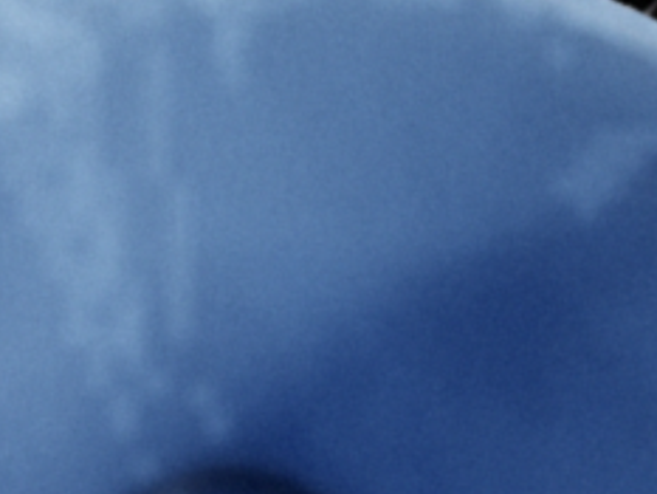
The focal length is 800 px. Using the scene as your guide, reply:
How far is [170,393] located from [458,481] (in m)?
0.038

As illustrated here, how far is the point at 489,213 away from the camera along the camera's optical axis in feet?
0.224

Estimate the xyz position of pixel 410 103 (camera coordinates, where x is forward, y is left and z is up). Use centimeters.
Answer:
(6.2, -0.6, 1.1)

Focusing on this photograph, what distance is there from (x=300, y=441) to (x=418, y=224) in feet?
0.195

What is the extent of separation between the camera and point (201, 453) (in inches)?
5.08

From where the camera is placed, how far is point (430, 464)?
4.10 inches

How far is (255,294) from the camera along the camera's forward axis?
0.090 metres

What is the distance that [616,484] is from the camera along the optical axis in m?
0.076

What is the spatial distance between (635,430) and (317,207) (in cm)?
3.3

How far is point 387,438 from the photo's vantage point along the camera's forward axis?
0.355 ft

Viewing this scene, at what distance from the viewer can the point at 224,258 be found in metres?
0.083

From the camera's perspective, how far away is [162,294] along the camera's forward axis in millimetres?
87

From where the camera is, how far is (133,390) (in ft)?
0.338

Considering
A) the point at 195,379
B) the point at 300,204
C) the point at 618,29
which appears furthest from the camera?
the point at 195,379

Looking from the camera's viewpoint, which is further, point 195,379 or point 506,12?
point 195,379

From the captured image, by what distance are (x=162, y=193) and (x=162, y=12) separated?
0.021m

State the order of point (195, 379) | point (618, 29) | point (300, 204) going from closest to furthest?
point (618, 29) < point (300, 204) < point (195, 379)

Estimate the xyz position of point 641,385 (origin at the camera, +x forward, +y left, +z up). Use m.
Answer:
(0.068, -0.025, -0.011)

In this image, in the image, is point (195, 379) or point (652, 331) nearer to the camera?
point (652, 331)

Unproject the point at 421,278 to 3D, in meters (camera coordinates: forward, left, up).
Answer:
(0.080, -0.009, -0.003)

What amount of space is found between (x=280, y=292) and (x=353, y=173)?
0.023 m

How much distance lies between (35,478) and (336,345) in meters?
0.042
